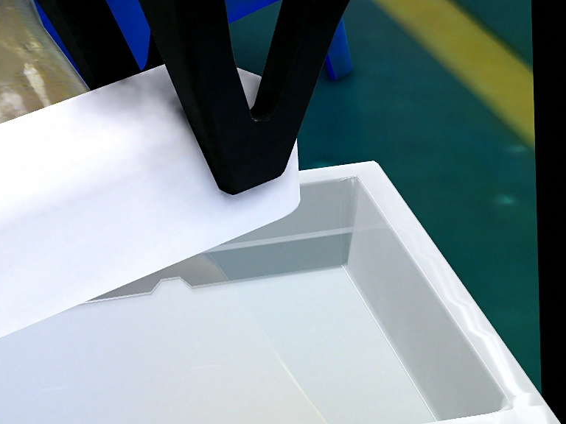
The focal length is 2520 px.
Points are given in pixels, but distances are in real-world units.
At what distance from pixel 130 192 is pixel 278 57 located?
1.55 inches

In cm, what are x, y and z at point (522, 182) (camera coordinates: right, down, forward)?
(22.4, -2.7, 235.9)

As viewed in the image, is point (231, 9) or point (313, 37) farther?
point (231, 9)

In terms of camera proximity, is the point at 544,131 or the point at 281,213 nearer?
the point at 281,213

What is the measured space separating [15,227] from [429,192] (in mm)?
1908

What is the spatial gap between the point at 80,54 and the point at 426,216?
5.981ft

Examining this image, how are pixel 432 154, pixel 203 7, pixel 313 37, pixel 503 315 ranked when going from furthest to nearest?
pixel 432 154 > pixel 503 315 > pixel 313 37 > pixel 203 7

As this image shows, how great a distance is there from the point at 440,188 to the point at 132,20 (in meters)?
0.332

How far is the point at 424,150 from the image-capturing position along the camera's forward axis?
96.20 inches

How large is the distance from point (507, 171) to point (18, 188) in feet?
6.393

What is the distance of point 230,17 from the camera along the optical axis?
2483 millimetres

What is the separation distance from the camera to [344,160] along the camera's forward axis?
243.3cm

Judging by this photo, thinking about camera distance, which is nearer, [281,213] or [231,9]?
[281,213]

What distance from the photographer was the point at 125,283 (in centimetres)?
47.6

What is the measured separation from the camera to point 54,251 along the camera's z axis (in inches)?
18.17

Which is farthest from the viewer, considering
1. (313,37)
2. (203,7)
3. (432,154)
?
(432,154)

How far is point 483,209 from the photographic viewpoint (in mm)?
2310

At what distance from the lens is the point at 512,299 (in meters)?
2.140

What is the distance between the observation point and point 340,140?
97.64 inches

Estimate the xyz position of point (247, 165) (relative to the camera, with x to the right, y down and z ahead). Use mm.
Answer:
(-7, -9, 482)

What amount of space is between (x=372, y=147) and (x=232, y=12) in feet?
0.636

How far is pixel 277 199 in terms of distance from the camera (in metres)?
0.497

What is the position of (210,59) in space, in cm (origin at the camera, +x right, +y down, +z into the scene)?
(-1.3, -2.8, 46.1)
